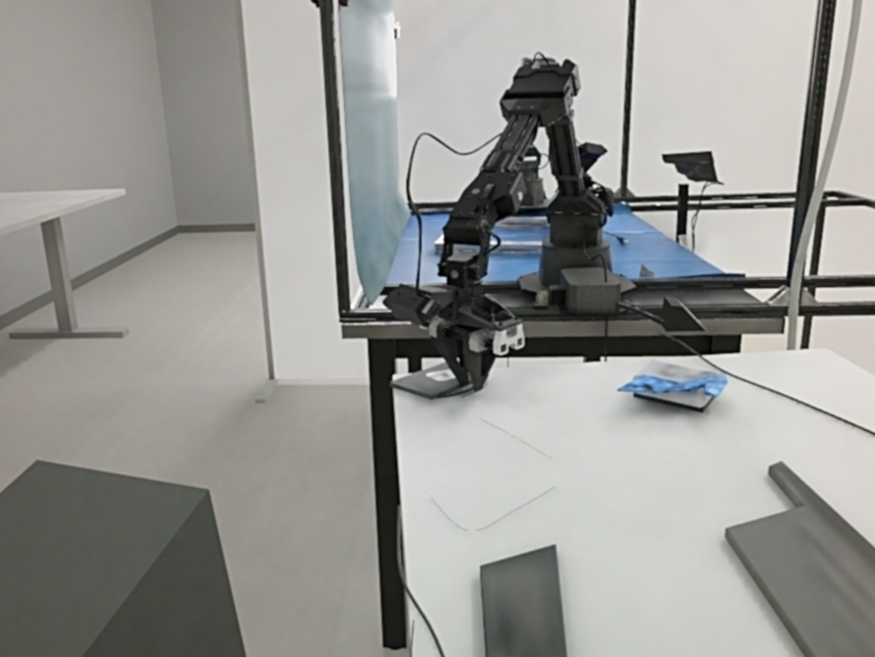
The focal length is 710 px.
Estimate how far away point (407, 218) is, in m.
2.131
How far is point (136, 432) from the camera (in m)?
2.495
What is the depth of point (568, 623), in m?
0.548
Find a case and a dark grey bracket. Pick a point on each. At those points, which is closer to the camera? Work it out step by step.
Case: at (668, 384), depth ≈ 88.1 cm
Dark grey bracket: at (535, 621), depth ≈ 53.5 cm
Compare the depths: 53.5 < 88.1
Closer: dark grey bracket
